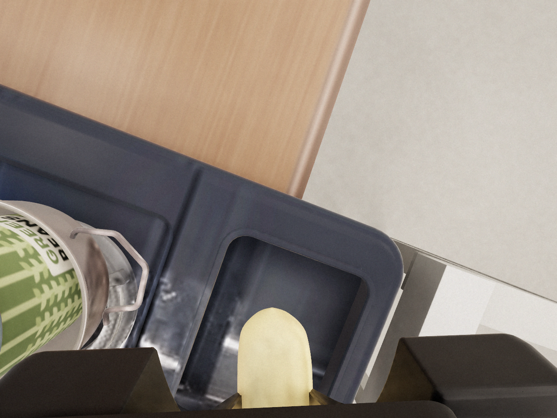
To point straight at the grey pot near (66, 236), the robot's hand shifts in its camera picture up.
With respect to the gripper tips, the lateral displacement of the grey pot is 3.4 in left.
The grey pot lies ahead of the gripper tips, along the gripper axis, by 0.6 in.
